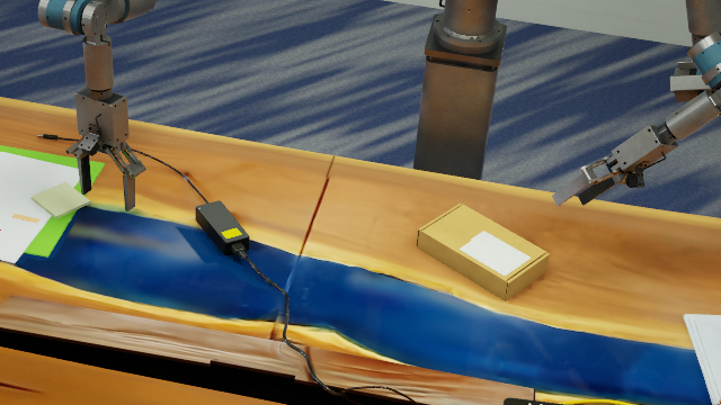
As the crow flies, the brown wooden panel at [94, 327] to the green paper sheet at [50, 240] is 0.27 m.
Of point [395, 142] and the brown cardboard box at [493, 253], the more remote from the camera is point [395, 142].
The range from the camera to the black power adapter brick at [234, 239] is 2.44 m.
